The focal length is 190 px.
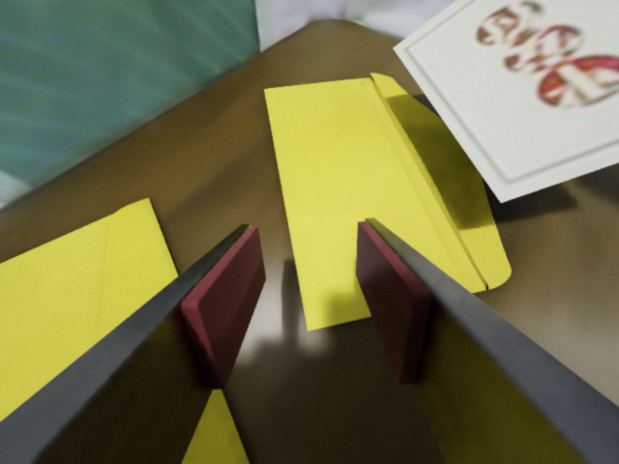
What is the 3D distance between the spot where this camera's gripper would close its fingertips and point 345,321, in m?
0.06

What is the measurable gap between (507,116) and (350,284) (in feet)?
0.40

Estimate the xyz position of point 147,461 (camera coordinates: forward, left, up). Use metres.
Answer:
(0.026, 0.022, -0.031)

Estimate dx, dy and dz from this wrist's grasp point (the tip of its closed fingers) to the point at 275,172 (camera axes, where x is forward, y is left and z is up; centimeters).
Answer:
(7.9, 2.7, 5.5)

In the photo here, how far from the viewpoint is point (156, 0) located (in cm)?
14.3

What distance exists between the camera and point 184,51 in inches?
6.79

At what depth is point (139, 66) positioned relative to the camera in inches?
6.08

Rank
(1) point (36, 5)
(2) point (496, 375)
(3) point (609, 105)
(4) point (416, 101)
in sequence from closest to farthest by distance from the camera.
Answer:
1. (2) point (496, 375)
2. (3) point (609, 105)
3. (1) point (36, 5)
4. (4) point (416, 101)

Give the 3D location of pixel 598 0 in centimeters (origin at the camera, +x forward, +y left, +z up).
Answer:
(9.3, -14.0, 11.2)

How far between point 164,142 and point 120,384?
0.20m

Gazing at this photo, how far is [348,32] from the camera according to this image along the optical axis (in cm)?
24.6

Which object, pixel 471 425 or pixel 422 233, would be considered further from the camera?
pixel 422 233

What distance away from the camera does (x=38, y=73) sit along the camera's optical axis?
120 millimetres

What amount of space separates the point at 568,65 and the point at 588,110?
0.03 m

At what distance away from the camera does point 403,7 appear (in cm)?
22.7

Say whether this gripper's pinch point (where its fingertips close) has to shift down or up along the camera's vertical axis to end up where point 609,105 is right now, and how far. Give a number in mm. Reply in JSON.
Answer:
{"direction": "up", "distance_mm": 62}

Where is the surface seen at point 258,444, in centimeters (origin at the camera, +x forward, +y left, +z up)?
(9.0, 2.4, -10.0)

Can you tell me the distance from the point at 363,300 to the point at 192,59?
0.838 ft

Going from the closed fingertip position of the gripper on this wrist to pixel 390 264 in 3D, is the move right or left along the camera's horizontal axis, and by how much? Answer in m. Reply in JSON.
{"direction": "right", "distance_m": 0.018}

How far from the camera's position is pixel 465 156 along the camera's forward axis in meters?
0.15

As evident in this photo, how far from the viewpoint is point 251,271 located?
62 mm

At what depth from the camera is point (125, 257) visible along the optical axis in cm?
11.8

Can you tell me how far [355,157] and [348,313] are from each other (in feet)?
0.39

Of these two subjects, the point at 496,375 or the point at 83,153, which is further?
the point at 83,153

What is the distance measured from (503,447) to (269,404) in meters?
0.11

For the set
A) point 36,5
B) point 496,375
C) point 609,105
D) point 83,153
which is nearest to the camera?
point 496,375

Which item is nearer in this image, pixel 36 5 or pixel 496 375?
pixel 496 375
